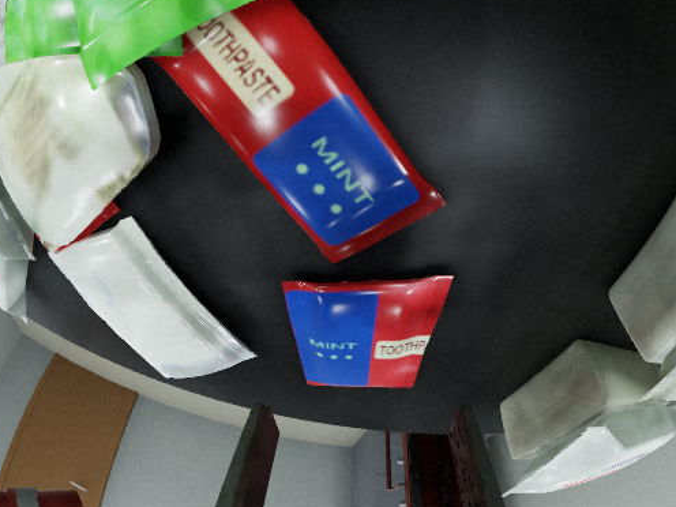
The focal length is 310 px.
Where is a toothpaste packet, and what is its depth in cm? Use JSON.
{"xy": [365, 327], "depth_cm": 13.3}
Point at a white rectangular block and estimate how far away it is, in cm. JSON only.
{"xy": [567, 383], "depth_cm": 15.2}
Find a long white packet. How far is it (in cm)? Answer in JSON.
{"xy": [162, 316], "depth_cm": 12.9}
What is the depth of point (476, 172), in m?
0.099
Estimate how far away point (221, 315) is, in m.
0.143
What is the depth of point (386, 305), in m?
0.124
